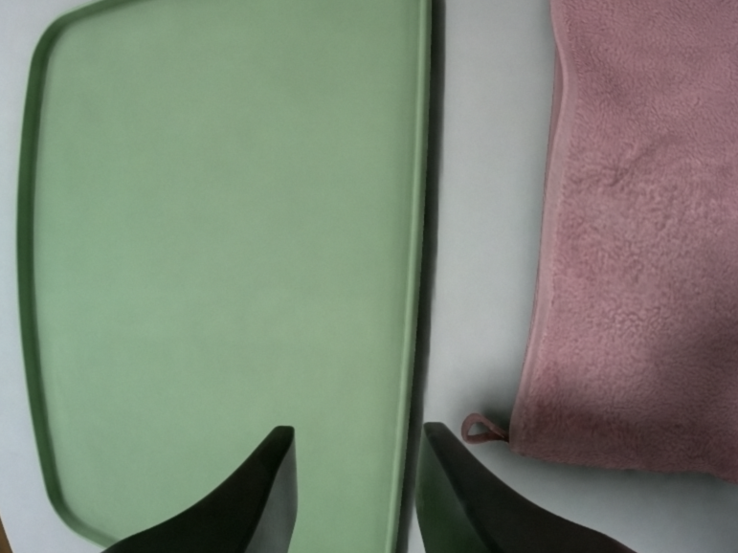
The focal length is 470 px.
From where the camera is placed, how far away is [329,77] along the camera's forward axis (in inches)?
8.06

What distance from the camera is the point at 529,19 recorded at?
0.603 ft

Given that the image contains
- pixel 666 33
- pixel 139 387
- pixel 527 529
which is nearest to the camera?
pixel 527 529

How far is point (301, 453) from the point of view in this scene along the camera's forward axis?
0.740ft

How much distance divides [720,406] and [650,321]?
59 mm

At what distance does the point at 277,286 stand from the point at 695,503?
0.799 ft

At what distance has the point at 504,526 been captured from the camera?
64mm

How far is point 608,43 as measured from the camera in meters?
0.17

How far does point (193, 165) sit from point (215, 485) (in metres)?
0.18

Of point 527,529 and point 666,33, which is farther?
point 666,33

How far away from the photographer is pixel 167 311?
9.30 inches

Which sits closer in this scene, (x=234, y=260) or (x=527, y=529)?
(x=527, y=529)

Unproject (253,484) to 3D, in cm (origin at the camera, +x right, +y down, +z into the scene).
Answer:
(-2.2, 4.0, 8.2)

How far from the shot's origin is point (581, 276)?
0.18 meters

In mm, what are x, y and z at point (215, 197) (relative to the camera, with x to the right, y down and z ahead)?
(-76, -40, 223)

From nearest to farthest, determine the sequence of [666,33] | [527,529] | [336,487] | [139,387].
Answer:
[527,529]
[666,33]
[336,487]
[139,387]

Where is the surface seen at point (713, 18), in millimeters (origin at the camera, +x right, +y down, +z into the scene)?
(158, -119, 152)

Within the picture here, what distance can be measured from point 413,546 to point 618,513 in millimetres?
109

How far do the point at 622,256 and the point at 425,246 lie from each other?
3.36 inches

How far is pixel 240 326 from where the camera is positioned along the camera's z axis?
226mm

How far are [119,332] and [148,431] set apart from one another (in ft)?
0.20

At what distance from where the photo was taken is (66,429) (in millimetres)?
268

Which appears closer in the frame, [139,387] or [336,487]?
[336,487]
